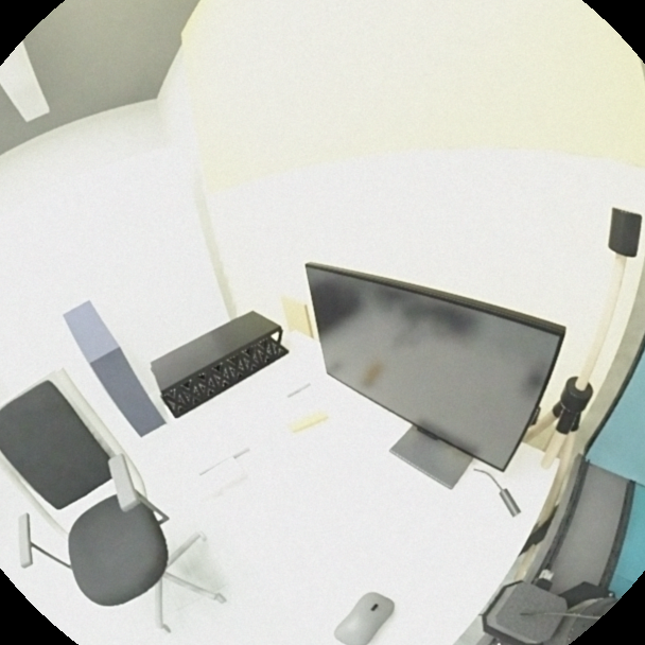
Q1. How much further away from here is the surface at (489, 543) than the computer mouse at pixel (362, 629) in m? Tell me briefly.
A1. 0.101 metres more distance.

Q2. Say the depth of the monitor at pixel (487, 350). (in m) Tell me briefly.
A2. Around 0.368 metres.

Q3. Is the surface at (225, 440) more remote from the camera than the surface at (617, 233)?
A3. yes

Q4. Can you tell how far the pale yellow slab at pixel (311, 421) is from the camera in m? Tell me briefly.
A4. Looks like 0.706 metres.

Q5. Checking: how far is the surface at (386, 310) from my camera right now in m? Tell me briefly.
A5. Around 0.501 metres.

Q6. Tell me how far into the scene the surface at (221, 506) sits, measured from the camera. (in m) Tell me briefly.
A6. Somewhere near 0.521 metres.

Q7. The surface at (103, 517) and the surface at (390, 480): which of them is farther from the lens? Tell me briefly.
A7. The surface at (103, 517) is further away.

